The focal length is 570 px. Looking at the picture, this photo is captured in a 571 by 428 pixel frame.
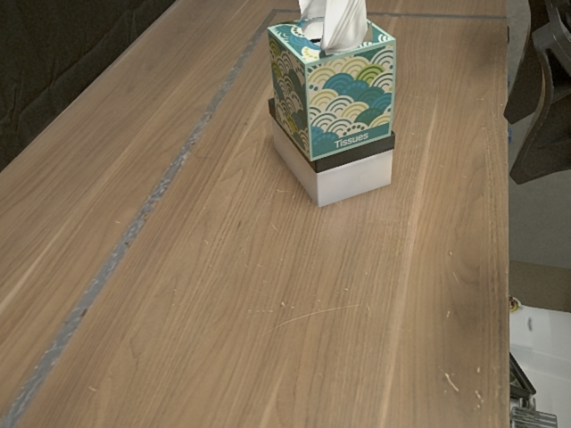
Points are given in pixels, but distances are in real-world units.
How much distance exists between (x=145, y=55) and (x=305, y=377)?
80.2 cm

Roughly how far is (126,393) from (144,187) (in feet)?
1.09

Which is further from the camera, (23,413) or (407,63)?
(407,63)

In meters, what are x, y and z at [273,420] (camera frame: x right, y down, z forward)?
(-0.011, 0.194, 0.540)

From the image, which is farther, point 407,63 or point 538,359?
point 538,359

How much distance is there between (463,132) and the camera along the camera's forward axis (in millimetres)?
865

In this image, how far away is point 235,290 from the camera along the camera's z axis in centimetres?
66.5

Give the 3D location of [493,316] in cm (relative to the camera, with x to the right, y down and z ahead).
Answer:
(22.1, 10.9, 61.0)

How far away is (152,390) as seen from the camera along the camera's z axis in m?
0.57

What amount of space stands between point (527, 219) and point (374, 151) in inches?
45.63

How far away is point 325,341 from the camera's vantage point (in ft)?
1.98

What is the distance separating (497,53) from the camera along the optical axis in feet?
3.42

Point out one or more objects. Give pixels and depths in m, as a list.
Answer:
- white box (335, 178): 0.741 m
- teal patterned tissue box (315, 115): 0.663 m

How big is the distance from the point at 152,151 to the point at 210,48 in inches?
13.76

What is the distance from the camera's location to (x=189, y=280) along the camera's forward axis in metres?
0.68

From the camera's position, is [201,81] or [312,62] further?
[201,81]

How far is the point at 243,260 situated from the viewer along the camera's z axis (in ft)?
2.29

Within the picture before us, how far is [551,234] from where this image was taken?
67.92 inches
